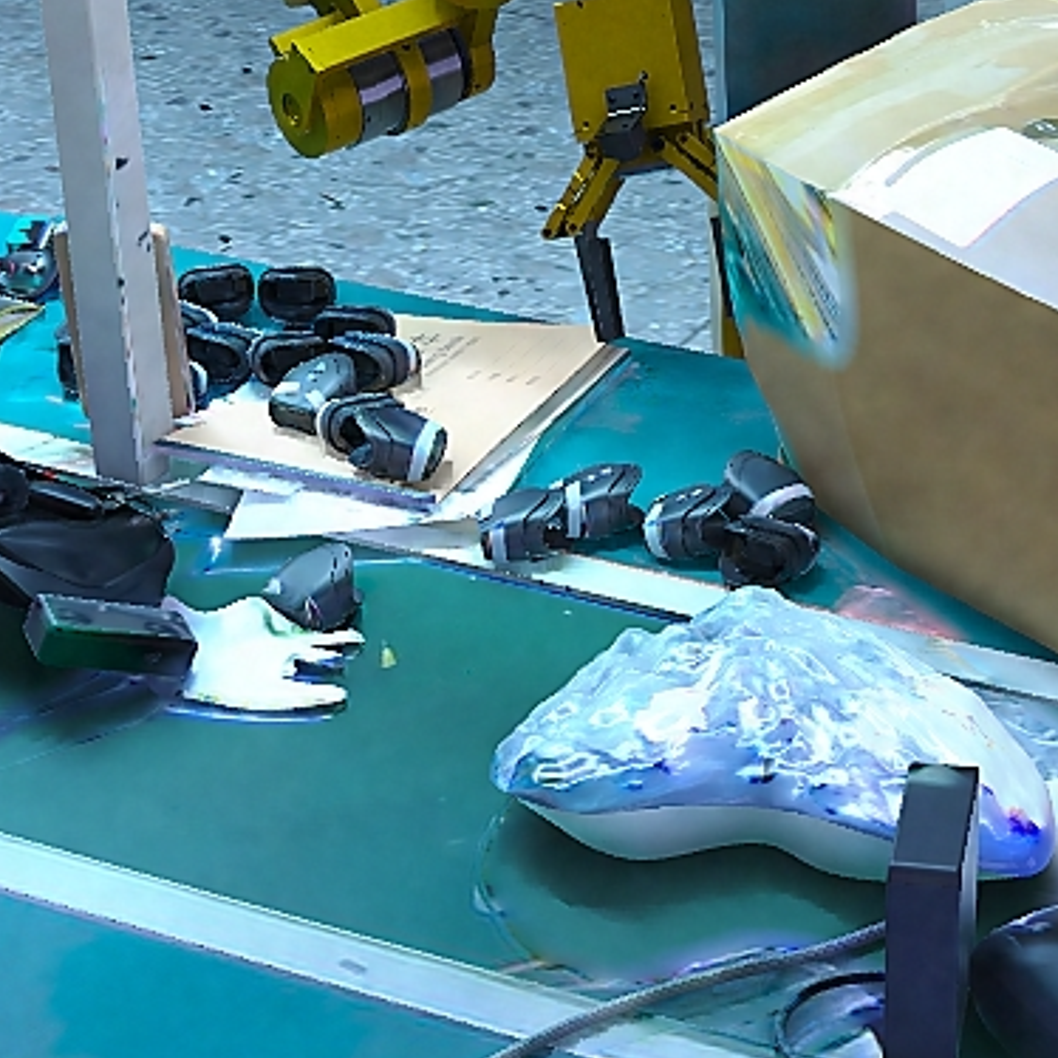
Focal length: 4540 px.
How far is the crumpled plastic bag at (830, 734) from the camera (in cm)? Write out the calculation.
True span: about 28.2 cm
Opposite edges: (535, 708), (1024, 752)
Span in the image = sqrt((1024 - 535)^2 + (752 - 708)^2) = 491 px
Depth = focal length * true span / span in the image = 4540 * 28.2 / 491 = 260.7 cm
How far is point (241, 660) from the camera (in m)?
2.76
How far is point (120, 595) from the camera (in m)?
2.80
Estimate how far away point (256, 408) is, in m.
3.07
